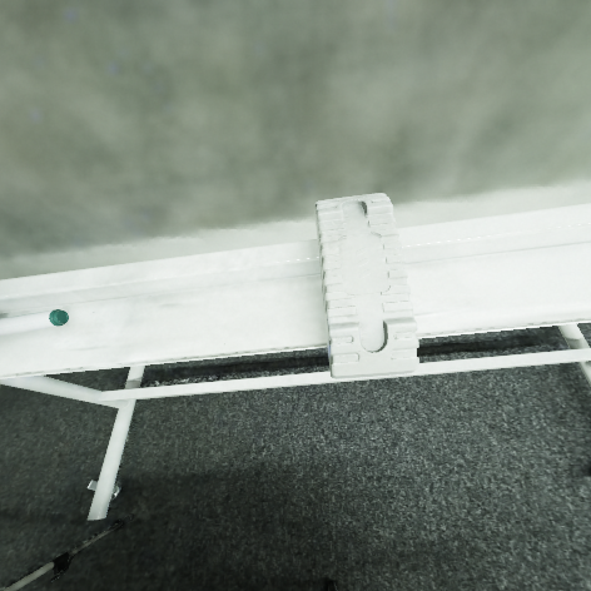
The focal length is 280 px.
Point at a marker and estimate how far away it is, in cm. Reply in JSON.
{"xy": [61, 316], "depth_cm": 27.2}
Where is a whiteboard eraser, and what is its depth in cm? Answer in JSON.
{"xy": [381, 304], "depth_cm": 17.0}
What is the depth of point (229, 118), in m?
0.417
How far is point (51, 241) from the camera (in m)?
0.617
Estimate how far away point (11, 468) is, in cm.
85.7
